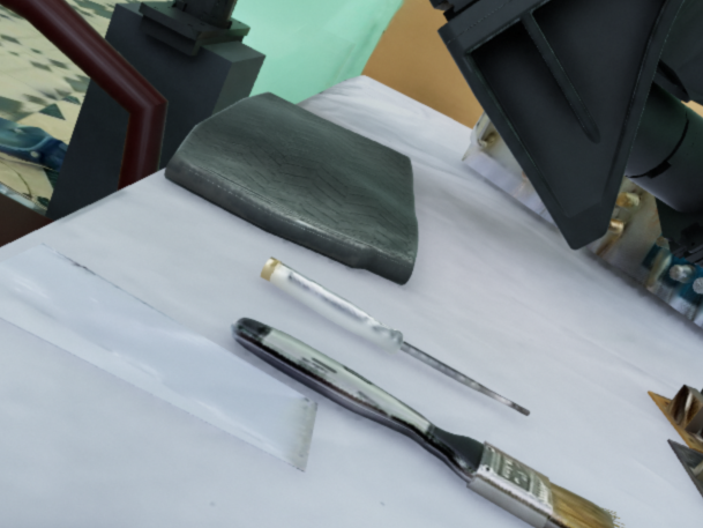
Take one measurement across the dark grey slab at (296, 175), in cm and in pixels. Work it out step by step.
True size ≈ 16.5 cm
Opposite edges: (194, 127), (418, 232)
Size in pixels = sqrt((418 - 194)^2 + (232 - 127)^2) = 247 px
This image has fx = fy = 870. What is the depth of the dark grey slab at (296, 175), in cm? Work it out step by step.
Distance from the camera = focal length * true size / size in pixels = 870 * 16.5 / 247 = 58.1 cm
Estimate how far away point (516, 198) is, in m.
0.897
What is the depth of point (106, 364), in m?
0.312
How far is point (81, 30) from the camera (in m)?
0.802
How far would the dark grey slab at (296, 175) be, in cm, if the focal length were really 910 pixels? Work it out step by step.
Distance from the camera = focal length * true size / size in pixels = 910 * 16.5 / 247 = 60.8 cm
